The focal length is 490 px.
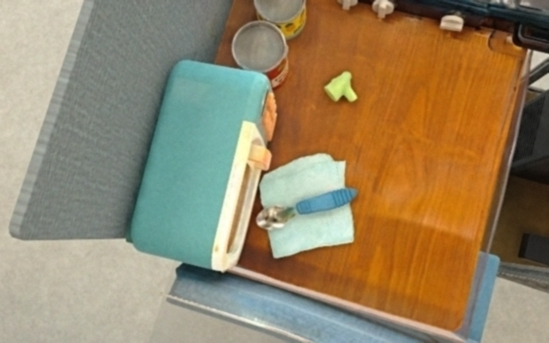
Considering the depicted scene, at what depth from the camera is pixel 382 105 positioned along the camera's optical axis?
2.120ft

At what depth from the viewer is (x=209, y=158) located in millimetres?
497

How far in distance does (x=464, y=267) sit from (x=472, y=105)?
0.691ft

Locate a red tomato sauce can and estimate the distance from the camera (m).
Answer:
[247, 49], 0.590 m

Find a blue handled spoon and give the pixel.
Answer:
(272,222)

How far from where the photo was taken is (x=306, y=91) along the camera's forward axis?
0.655 m

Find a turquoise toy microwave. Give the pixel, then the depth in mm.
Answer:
(229,144), 497 mm

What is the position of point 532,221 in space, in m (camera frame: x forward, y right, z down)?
(1.113, 0.591, 0.115)

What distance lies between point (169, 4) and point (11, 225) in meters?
0.267

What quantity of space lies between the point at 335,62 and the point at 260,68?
0.413 feet

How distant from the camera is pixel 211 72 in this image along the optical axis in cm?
51.5

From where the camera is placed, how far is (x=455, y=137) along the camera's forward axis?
2.080 feet

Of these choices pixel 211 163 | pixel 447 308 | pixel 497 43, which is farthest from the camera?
pixel 497 43

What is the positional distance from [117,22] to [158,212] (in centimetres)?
19.1

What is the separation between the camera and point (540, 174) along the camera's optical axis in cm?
104.1

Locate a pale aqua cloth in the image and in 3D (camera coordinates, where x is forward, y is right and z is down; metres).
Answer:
(280, 192), at (0.635, 0.008, 0.028)

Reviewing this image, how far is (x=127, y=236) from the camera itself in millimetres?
504

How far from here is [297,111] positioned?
2.141ft

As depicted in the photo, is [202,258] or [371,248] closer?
[202,258]

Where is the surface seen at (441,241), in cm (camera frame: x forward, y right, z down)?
(61.8, 21.3, 8.9)

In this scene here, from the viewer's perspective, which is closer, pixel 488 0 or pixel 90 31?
pixel 90 31
